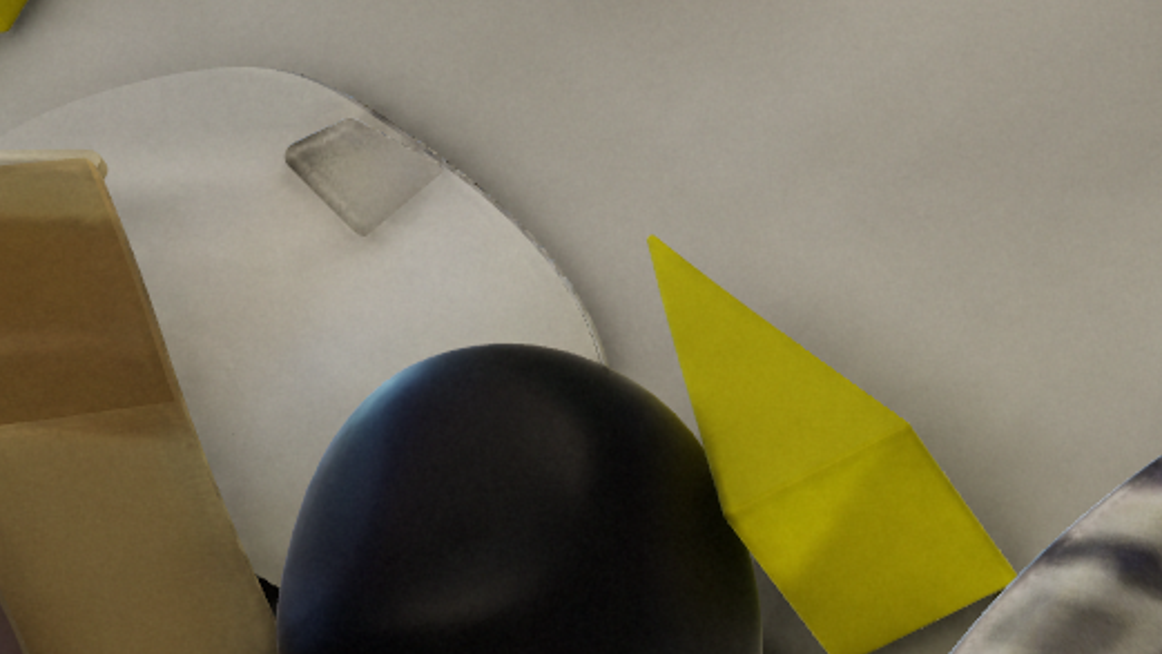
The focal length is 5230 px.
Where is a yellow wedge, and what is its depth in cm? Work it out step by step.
Location: (799, 431)
Edges: (716, 490), (859, 388)
Apparent size = sqrt((859 - 716)^2 + (490 - 388)^2) = 176 px
Real size ≈ 2.0 cm
Distance = focal length * real size / apparent size = 5230 * 2.0 / 176 = 59.4 cm
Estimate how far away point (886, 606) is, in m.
0.613
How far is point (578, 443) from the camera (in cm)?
58.9
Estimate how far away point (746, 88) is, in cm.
70.3
